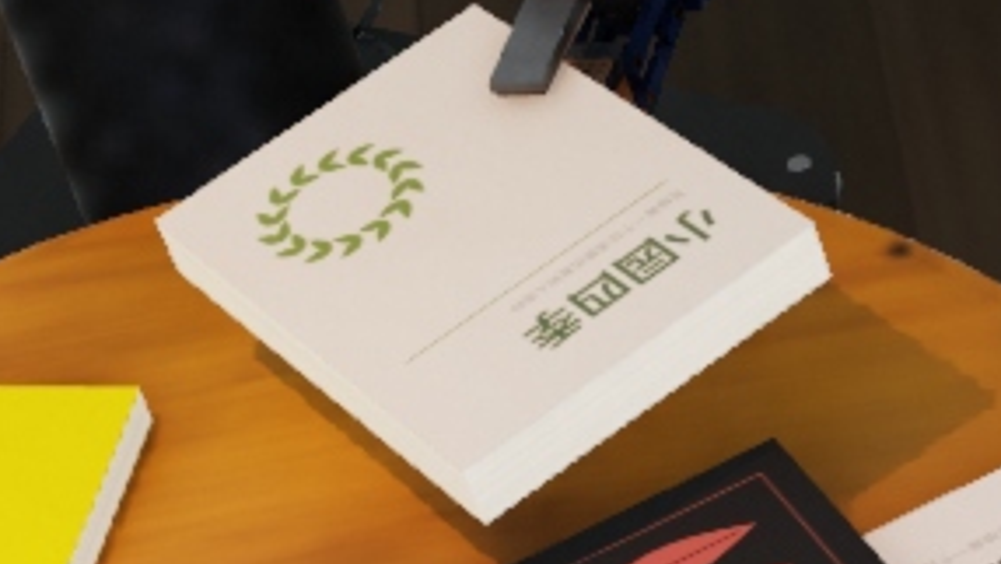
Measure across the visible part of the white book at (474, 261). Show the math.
Actual span ≈ 15.5 cm
Edges: (312, 378), (664, 126)
Span in the image = √((664 - 312)² + (378 - 126)²) = 433 px
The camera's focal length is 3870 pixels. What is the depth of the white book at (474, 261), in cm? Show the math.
Depth = focal length · actual span / span in the image = 3870 · 15.5 / 433 = 138.5 cm
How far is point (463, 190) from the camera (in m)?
1.382
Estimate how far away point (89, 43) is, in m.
1.812
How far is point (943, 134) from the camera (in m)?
2.614
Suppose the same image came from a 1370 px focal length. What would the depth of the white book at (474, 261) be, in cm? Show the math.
Depth = focal length · actual span / span in the image = 1370 · 15.5 / 433 = 49.0 cm
